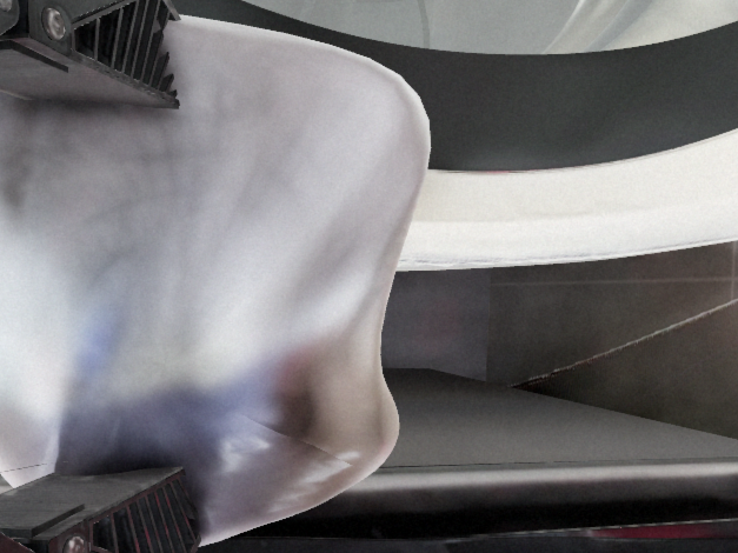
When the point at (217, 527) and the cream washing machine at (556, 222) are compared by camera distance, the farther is the cream washing machine at (556, 222).
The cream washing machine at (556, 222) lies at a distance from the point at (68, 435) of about 0.29 m.
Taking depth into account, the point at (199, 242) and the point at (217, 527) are 0.06 m apart.
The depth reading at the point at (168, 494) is 0.15 m.
